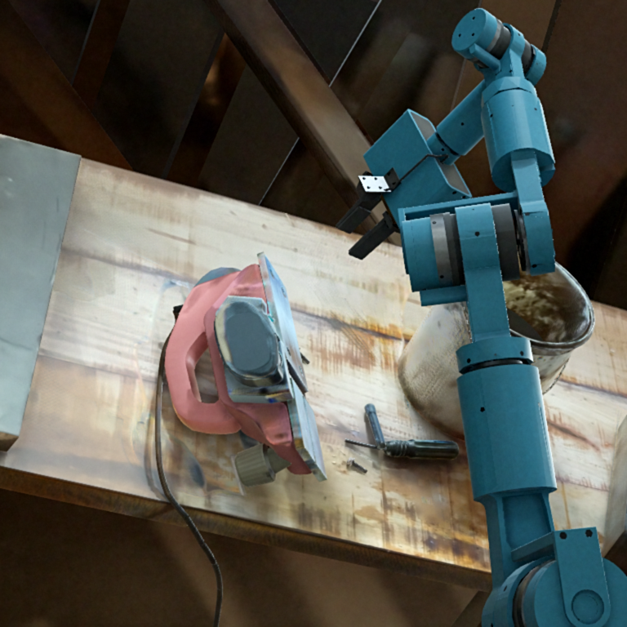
Query: From this vantage point, how far off is the metal socket wrench at 377,429 (metres)?
Result: 1.94 m, roughly.
Query: Straight-line distance, the metal socket wrench at 377,429 to the power cord at 180,509 (metres)?
Result: I'd say 0.31 m.
Query: Check which of the point at 475,316 and the point at 450,571 is farther from the camera.
Result: the point at 450,571
Query: From where this photo was taken, how far away is the power cord at 180,509 (metres)?
Result: 1.76 m from the camera.
